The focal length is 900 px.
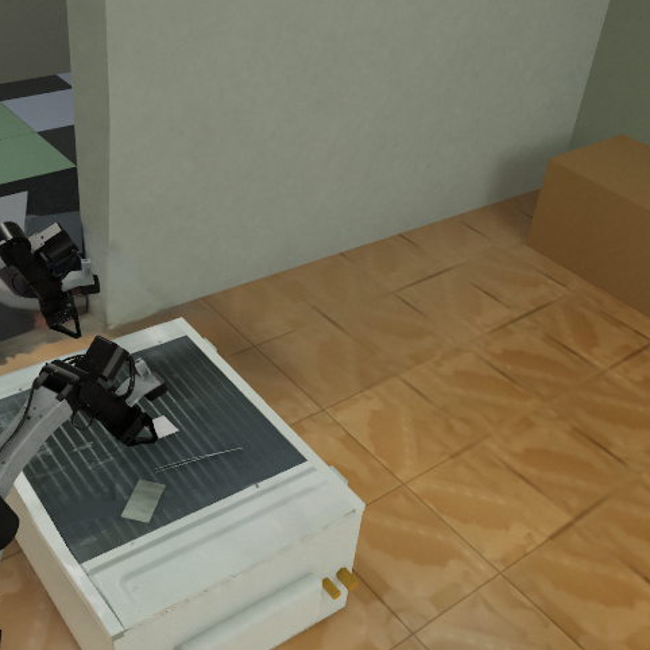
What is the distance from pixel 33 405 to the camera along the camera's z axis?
4.711ft

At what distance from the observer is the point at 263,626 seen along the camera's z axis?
1574mm

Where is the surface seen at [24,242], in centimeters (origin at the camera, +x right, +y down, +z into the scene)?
(-60.1, -16.6, 179.4)

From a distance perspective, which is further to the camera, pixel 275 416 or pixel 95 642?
pixel 275 416

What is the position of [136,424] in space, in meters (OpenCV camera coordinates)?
(-0.335, 0.177, 1.598)

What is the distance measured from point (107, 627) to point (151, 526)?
0.210 m

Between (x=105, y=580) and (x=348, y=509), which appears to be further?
(x=348, y=509)

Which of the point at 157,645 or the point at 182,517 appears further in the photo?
the point at 182,517

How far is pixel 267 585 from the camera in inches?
62.25

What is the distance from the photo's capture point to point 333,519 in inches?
63.11

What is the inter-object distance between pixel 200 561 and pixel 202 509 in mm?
116

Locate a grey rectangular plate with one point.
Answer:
[142,509]

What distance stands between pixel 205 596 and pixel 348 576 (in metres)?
0.333

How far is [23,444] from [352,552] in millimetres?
656

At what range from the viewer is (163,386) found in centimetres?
162.8

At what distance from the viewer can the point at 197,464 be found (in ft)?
5.515

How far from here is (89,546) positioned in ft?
4.929

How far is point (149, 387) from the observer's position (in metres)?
1.611
